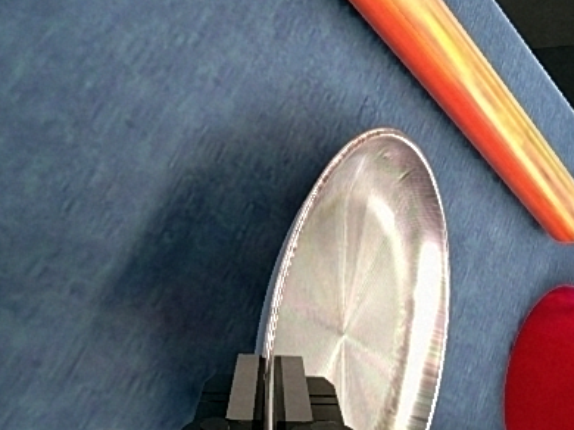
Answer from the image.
**how far do I still have to push forward to be even with the stick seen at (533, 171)**
The axial distance from the jaws to the stick is 138 mm.

**Is the stick on the left or right of the gripper as seen in the photo?**
To center on the stick, the arm must translate right.

**lateral delta fingertips to the red tape roll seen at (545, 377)**
I need to move sideways to line up with the red tape roll, and the move is 133 mm to the right.

**how far up or down should you move the gripper, in its own frame, to line up on the stick?**
The up/down offset of the stick from the tool axis, in the gripper's own frame, is 45 mm up.

